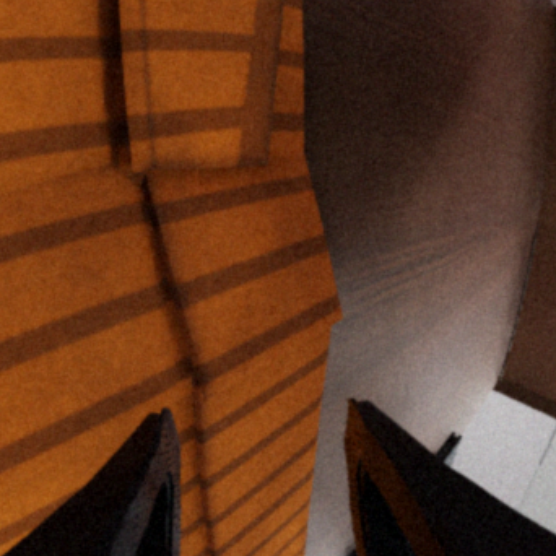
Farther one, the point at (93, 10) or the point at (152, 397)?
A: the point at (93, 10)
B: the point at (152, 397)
B

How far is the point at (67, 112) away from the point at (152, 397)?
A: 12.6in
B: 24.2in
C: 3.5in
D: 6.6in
C

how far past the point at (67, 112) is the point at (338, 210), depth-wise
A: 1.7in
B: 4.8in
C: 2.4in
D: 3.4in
B

